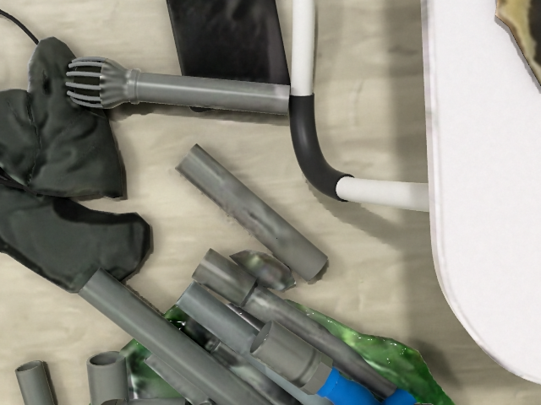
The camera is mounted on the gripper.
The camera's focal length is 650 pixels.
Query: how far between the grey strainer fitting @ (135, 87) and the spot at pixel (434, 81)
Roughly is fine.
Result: Around 0.27 m
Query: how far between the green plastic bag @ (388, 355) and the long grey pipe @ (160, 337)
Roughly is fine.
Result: Around 0.17 m
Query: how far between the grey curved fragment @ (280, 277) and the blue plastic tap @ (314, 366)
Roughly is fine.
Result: Around 0.07 m
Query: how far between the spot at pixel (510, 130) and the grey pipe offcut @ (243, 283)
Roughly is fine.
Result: Around 0.28 m
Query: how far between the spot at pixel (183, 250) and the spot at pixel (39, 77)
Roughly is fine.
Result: Around 0.16 m
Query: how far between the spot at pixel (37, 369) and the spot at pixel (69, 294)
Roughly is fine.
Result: Around 0.06 m
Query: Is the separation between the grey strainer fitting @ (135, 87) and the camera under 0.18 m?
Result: No
